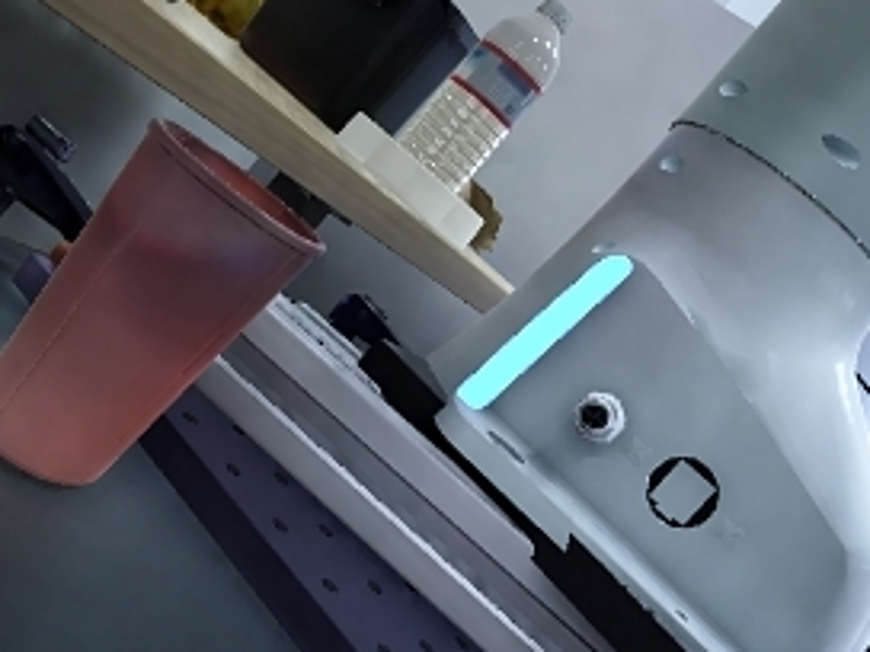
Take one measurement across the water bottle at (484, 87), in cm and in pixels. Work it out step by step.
Actual size ≈ 6.1 cm
Edge pixels: (460, 67), (521, 119)
Size in the image = √((521 - 460)² + (119 - 67)²) = 80 px
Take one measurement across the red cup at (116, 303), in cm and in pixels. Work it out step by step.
Actual size ≈ 4.2 cm
Edge pixels: (67, 254), (193, 380)
Size in the image = √((193 - 67)² + (380 - 254)²) = 178 px
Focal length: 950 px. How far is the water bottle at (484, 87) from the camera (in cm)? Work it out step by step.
Depth = focal length · actual size / size in the image = 950 · 6.1 / 80 = 72.4 cm
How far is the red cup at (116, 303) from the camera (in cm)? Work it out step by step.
Depth = focal length · actual size / size in the image = 950 · 4.2 / 178 = 22.4 cm
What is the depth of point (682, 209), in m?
0.342
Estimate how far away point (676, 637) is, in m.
0.285
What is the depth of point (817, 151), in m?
0.327
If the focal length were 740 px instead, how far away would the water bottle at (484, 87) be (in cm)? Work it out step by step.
Depth = focal length · actual size / size in the image = 740 · 6.1 / 80 = 56.4 cm
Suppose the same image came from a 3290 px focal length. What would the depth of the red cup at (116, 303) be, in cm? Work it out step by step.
Depth = focal length · actual size / size in the image = 3290 · 4.2 / 178 = 77.6 cm
